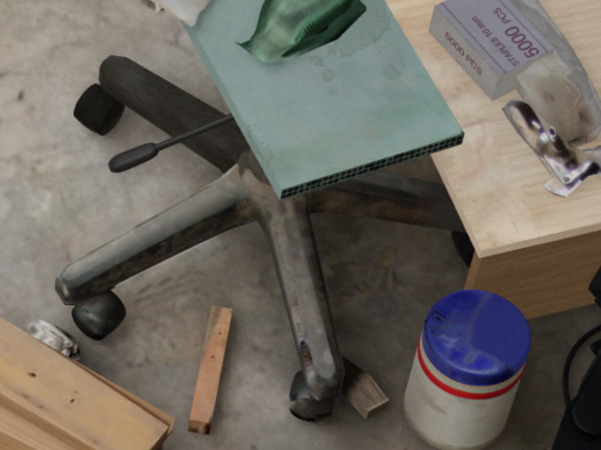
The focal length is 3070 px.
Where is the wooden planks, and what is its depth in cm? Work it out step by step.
Pixel: (119, 438)
Endpoints: (5, 408), (43, 342)
Span in the image = √((43 − 5)² + (408 − 342)²) = 76 px
Actual span ≈ 9.4 cm
Depth = focal length × actual span ÷ span in the image = 3070 × 9.4 ÷ 76 = 379.7 cm
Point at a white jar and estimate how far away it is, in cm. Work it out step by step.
Pixel: (453, 405)
Endpoints: (407, 385), (509, 413)
Span in the image = √((509 − 407)² + (413 − 385)²) = 106 px
Actual span ≈ 12.4 cm
Depth = focal length × actual span ÷ span in the image = 3070 × 12.4 ÷ 106 = 359.1 cm
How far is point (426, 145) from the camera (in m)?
3.42
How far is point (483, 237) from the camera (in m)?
3.62
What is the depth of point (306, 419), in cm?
368.0
